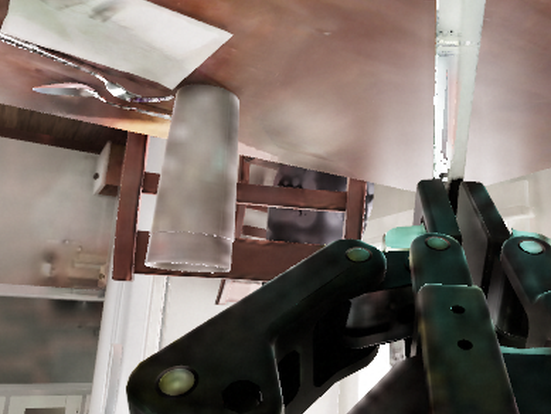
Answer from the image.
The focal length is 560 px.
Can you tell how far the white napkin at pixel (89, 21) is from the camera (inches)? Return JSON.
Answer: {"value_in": 20.4}
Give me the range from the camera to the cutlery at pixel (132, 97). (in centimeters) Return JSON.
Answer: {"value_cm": 63.3}
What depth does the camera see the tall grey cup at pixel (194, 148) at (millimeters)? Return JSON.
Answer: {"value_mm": 606}
